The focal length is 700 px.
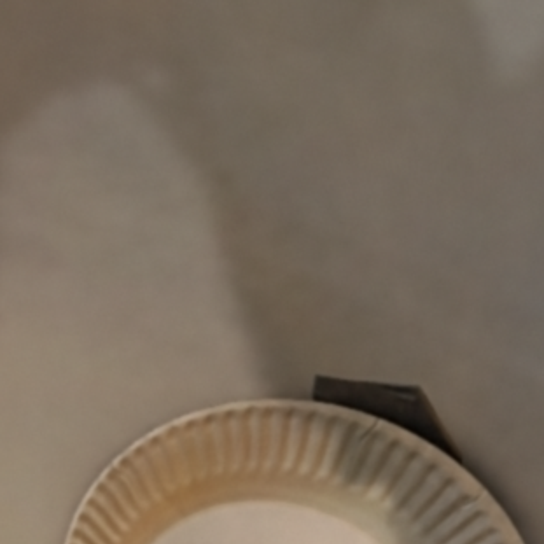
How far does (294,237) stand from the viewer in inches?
11.71

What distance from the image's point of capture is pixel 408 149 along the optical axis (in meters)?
0.291

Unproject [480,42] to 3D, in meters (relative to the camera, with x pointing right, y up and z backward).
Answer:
(0.090, 0.103, -0.289)

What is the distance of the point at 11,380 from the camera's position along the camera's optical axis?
321 mm

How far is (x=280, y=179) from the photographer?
0.988 ft

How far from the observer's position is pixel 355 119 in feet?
0.974

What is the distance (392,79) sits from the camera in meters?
0.295

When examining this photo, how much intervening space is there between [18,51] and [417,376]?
25.7cm

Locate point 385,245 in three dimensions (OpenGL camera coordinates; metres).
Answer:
(0.048, 0.011, -0.289)

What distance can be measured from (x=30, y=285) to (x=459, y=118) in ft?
0.696

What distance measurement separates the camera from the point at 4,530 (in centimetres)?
31.6

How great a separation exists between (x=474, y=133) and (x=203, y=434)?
17.4 cm

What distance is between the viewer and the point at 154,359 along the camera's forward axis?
30.6cm

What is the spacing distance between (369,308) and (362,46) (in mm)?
117

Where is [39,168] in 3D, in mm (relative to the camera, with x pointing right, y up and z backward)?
(-115, 49, -328)

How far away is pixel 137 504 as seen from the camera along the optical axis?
291 millimetres
